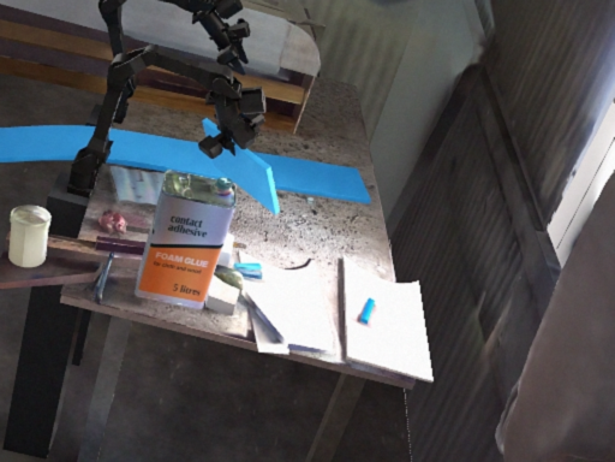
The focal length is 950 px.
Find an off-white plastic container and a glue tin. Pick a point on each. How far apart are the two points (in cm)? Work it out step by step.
Off-white plastic container: at (24, 244), depth ≈ 217.2 cm
Glue tin: at (186, 256), depth ≈ 221.3 cm
Gap in the image plane ≈ 36.7 cm
Depth gap = 221.3 - 217.2 = 4.1 cm
Straight-line distance = √(gap in the image plane² + depth gap²) = √(36.7² + 4.1²) = 36.9 cm
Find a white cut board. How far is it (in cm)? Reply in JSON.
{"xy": [297, 304], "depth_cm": 241.9}
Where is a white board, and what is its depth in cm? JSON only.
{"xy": [395, 324], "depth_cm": 247.5}
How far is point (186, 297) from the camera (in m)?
2.28
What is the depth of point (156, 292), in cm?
226.6
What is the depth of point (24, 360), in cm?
281.1
